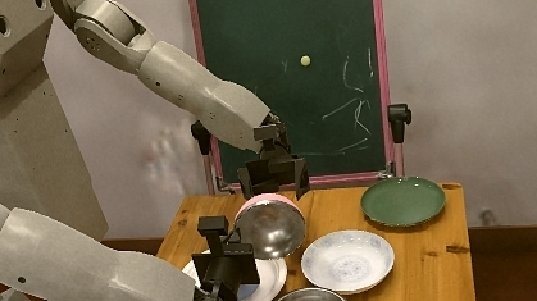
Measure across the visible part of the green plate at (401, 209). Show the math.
True size ≈ 18.0 cm
Edges: (360, 201), (445, 201)
Size in the image = 445 − 360 = 85 px
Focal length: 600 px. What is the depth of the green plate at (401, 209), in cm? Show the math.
Depth = focal length × true size ÷ size in the image = 600 × 18.0 ÷ 85 = 127.1 cm
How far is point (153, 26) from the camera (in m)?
1.892
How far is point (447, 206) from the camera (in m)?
1.285
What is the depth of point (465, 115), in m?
1.838
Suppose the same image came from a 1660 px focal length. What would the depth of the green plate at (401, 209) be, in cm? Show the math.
Depth = focal length × true size ÷ size in the image = 1660 × 18.0 ÷ 85 = 351.5 cm
